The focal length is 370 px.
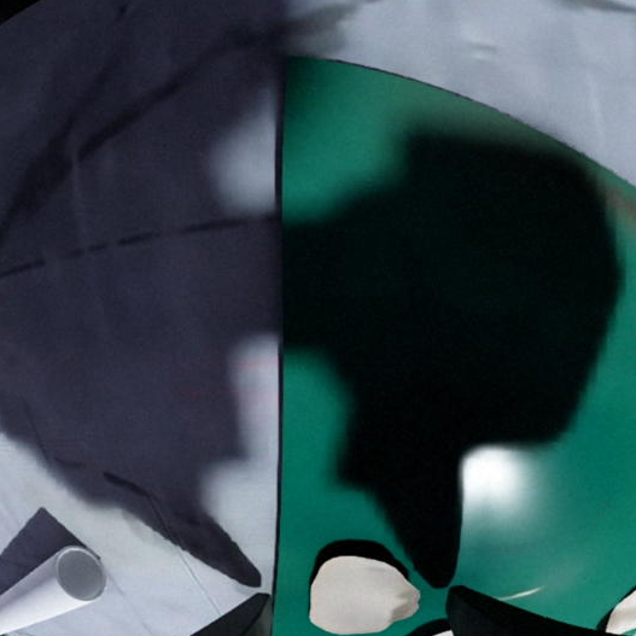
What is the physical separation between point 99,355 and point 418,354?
69 mm

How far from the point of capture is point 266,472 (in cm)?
8.0

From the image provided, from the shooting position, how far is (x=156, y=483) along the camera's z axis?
0.268 feet

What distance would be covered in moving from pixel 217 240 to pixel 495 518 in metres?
0.096

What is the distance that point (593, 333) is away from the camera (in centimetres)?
6.8

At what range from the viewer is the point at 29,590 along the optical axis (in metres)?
0.079

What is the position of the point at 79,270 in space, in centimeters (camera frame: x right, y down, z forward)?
(-5.2, -1.1, 6.9)

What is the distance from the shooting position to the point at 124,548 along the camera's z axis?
90 mm

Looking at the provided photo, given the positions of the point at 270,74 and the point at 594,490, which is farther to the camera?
the point at 594,490

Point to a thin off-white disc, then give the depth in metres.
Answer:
(346, 588), 0.084 metres

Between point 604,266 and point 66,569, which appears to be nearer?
point 604,266

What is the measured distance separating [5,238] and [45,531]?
10.0cm

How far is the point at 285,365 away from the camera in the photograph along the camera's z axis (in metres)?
0.070

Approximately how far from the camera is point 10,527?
0.093m

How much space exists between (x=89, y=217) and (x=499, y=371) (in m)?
0.092

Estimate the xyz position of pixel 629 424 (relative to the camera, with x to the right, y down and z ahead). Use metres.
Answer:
(0.087, 0.028, 0.074)

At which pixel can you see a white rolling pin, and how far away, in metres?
(47,589), 0.074 metres

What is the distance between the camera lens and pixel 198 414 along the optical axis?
3.00 inches

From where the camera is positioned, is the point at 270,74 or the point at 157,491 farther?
the point at 157,491
